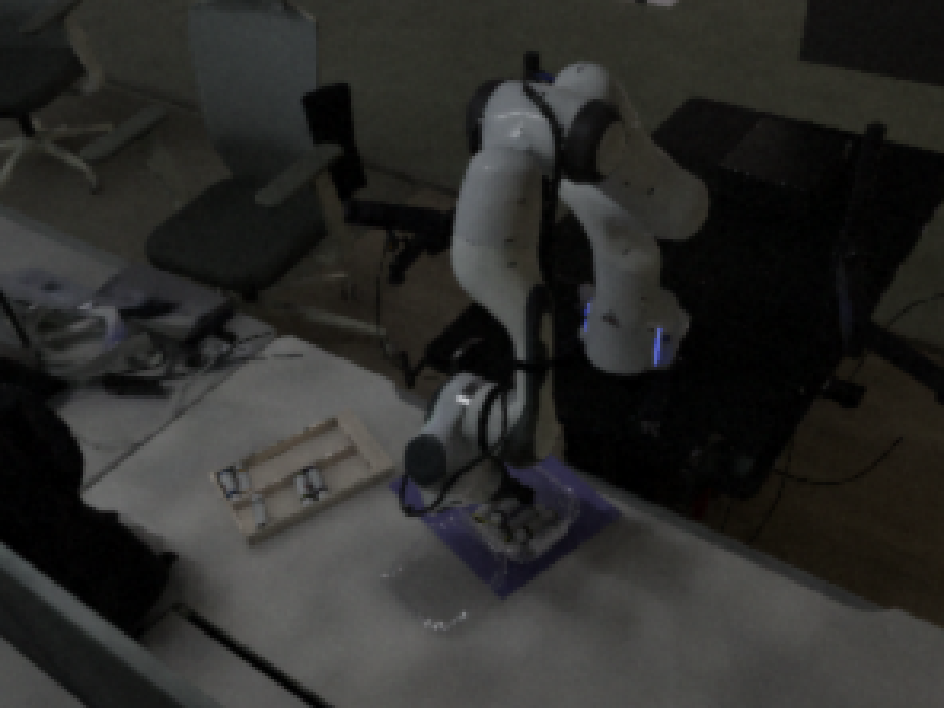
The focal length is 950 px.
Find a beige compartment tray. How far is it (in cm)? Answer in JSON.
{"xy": [361, 470], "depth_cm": 171.4}
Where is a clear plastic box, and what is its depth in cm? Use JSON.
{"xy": [428, 591], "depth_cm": 150.0}
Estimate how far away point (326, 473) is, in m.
1.716
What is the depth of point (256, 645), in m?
1.473
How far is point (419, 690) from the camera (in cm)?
139.5
